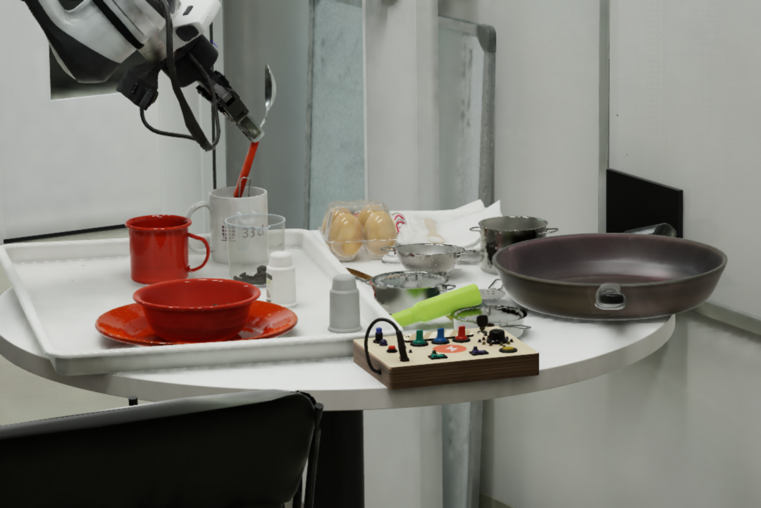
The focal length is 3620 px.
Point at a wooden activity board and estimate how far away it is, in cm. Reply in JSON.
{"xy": [430, 360], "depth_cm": 440.3}
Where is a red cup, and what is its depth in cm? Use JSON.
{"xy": [153, 247], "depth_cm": 489.4}
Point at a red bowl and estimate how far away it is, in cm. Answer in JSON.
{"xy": [166, 300], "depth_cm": 466.8}
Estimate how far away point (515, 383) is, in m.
4.452
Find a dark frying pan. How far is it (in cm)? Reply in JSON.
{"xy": [638, 282], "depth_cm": 490.1}
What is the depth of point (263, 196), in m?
5.028
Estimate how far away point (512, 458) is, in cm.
610.9
